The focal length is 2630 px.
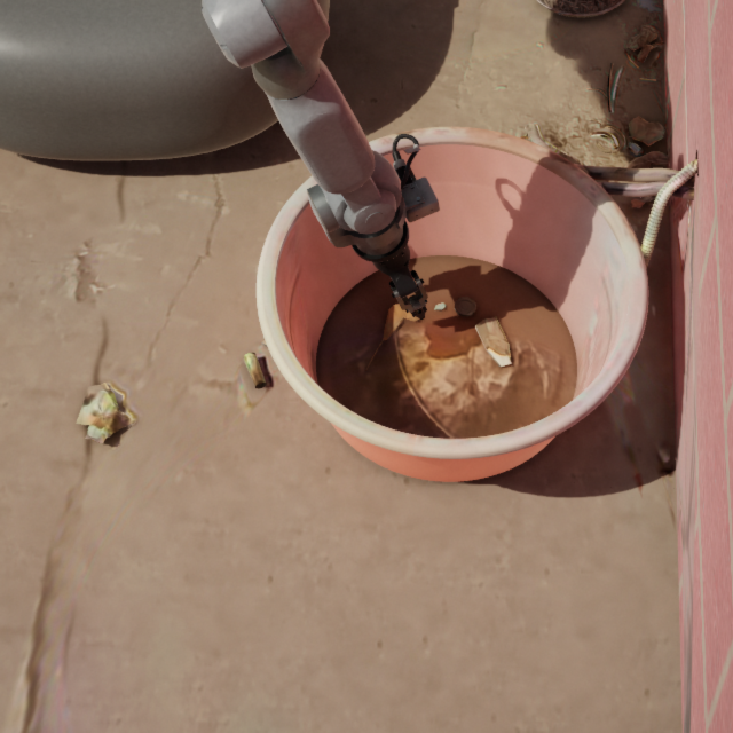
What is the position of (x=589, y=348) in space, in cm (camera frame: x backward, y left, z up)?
(-330.5, -28.0, 2.2)

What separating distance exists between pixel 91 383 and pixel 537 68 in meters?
0.772

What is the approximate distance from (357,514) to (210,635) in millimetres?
241

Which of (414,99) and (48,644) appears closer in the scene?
(48,644)

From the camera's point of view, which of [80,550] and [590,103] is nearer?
[80,550]

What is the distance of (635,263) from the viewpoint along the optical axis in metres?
3.202

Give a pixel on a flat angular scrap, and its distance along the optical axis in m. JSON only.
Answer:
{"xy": [493, 338], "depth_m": 3.347}

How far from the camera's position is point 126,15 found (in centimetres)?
331.2

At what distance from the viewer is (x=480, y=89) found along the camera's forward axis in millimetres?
3579

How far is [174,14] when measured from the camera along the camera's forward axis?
3.313 meters

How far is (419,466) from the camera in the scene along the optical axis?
10.461ft

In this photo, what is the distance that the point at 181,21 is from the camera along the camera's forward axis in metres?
3.309

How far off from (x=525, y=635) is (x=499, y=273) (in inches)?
20.24

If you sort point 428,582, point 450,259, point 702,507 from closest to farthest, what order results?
point 702,507 < point 428,582 < point 450,259

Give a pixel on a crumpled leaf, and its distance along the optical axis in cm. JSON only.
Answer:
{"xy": [107, 419], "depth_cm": 328.5}

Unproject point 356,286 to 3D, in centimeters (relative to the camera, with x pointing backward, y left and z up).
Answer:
(-339.6, 1.3, 10.3)

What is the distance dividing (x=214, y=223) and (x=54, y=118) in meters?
0.259

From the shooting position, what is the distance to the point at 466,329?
3.364 m

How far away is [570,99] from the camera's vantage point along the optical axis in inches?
140.56
